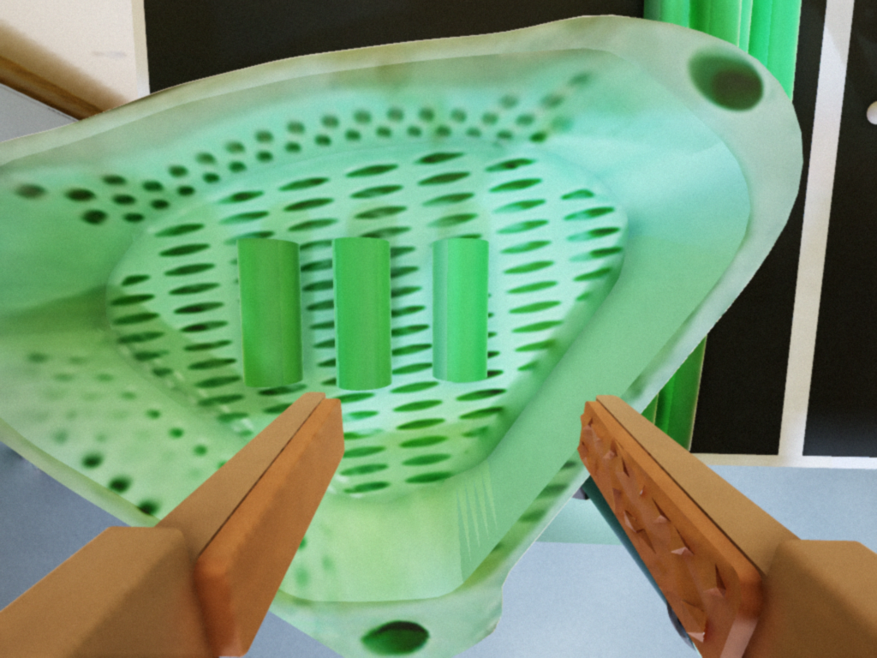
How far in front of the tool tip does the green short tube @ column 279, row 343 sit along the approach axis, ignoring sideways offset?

10.5 cm

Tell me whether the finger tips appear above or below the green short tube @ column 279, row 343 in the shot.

Below

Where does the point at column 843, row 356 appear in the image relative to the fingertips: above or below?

Above

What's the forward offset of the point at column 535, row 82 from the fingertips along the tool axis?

11.6 cm

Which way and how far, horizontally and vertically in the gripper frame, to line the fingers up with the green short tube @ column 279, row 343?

Left: 9.0 cm / down: 1.6 cm

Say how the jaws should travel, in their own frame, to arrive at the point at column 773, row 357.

Right: 29.6 cm / down: 6.7 cm / forward: 23.6 cm

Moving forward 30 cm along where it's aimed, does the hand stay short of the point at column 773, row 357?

No

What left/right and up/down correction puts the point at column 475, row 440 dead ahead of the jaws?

Right: 1.6 cm / down: 8.3 cm

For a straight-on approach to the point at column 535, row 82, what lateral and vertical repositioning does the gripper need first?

Right: 3.7 cm / up: 10.5 cm

